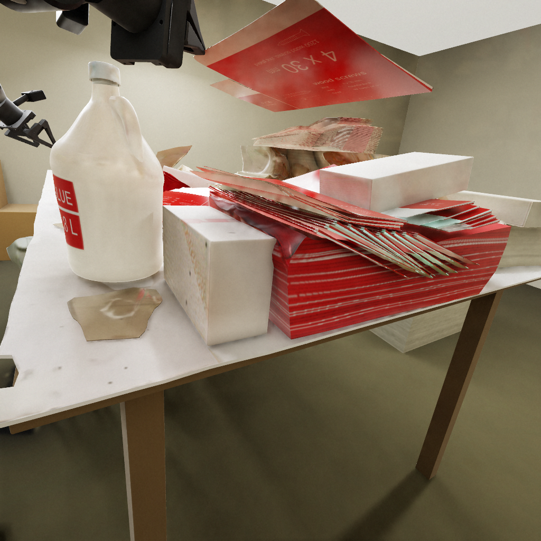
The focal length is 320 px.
> dist the flat red carton at [425, 207] to the white block at [362, 185]?
9.5 centimetres
> Tell me the distance from the viewpoint to the white plastic jug at [96, 210].
44.1 centimetres
> In this picture, how far from the camera is the flat red carton at [425, 207]?
45.4 centimetres
> How far apart, point to point, are the cardboard scrap at [128, 306] and the white plastic jug at [96, 210]?
14.3 centimetres
> Next: depth of point [270, 170] minus depth of the white block at [362, 185].
54.0 centimetres
> Distance of the cardboard scrap at [128, 306] from the lens?
42.6 centimetres
> If you stretched a string from point [306, 258] straight to point [270, 170], how long would it be?
72.6 centimetres
